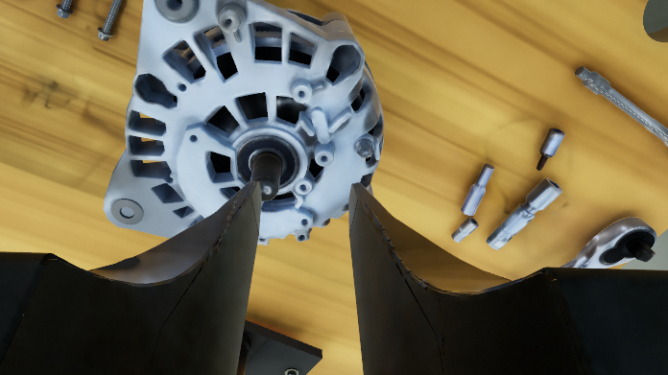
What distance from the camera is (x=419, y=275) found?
0.07 m

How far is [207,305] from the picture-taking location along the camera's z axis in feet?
0.28

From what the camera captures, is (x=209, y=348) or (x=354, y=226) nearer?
(x=209, y=348)

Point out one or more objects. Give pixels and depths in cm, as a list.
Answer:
- silver alternator (231, 122): 23.2 cm
- chrome ratchet wrench (609, 246): 39.9 cm

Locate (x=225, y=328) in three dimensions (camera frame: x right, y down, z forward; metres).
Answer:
(-0.026, 0.033, 0.102)

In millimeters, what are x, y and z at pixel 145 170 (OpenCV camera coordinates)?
(-108, -10, 238)

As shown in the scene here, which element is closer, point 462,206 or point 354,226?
point 354,226

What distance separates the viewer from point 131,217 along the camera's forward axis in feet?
0.81

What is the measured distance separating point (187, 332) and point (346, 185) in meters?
0.18

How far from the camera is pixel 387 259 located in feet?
0.29

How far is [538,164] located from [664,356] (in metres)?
0.37

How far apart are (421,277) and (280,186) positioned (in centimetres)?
17.2

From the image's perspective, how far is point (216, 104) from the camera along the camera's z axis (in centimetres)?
21.0

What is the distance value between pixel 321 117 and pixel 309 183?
0.04 m

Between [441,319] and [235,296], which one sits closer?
[441,319]

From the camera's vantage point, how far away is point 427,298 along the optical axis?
0.212 ft

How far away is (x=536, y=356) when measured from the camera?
3.6 centimetres

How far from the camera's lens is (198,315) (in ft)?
0.26
